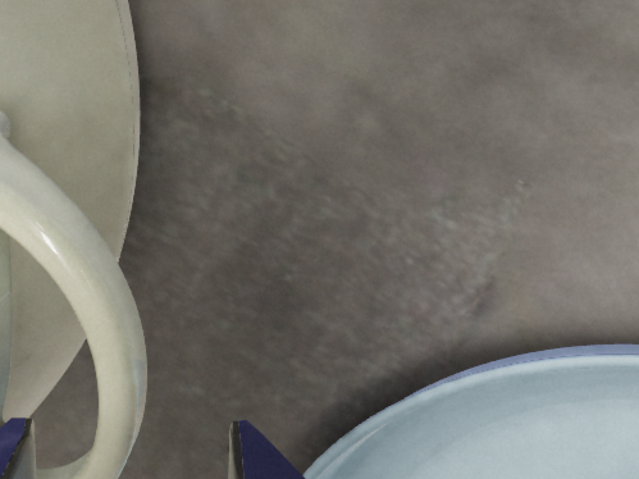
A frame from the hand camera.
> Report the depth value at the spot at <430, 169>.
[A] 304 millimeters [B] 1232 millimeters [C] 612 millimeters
[A] 304 millimeters
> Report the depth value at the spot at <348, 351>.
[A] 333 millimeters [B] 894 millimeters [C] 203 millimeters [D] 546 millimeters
[A] 333 millimeters
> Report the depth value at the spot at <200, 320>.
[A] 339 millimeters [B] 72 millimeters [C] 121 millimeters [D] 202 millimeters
[A] 339 millimeters
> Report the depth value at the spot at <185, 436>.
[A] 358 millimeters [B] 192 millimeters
[A] 358 millimeters
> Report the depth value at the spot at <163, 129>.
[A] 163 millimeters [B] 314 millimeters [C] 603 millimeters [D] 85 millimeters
[B] 314 millimeters
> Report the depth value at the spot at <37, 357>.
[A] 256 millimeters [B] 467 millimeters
[A] 256 millimeters
